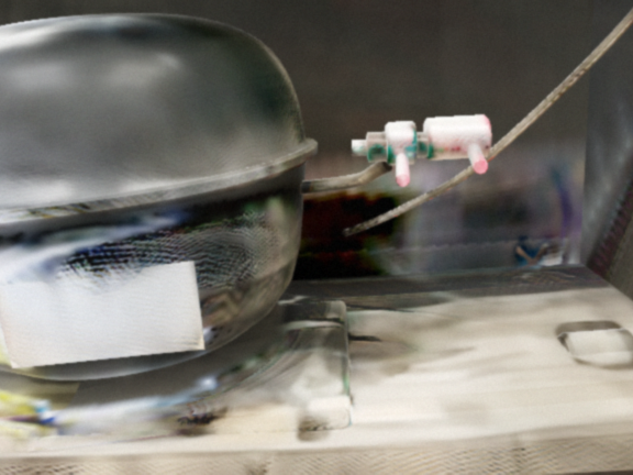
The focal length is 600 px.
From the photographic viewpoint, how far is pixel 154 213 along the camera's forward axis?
0.218 m

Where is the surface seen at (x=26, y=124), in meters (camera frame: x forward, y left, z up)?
(0.207, 0.098, 0.038)

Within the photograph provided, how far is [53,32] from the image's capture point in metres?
0.219

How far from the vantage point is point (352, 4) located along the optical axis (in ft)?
1.274

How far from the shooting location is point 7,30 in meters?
0.225

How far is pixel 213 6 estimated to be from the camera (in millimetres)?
393

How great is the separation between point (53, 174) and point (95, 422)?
115 mm

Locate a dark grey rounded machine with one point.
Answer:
(128,162)

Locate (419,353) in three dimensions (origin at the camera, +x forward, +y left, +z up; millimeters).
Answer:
(310, -54, -61)

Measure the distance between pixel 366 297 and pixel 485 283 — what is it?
0.081 meters

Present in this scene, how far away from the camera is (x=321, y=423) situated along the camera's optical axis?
25.2cm

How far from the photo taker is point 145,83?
0.214 m

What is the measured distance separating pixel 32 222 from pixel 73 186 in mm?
19

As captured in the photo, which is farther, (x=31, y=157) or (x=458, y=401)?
(x=458, y=401)

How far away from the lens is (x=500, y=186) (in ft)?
1.359

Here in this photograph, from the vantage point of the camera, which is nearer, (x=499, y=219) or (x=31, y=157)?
(x=31, y=157)

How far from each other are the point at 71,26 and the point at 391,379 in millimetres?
202

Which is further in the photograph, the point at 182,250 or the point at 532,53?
the point at 532,53
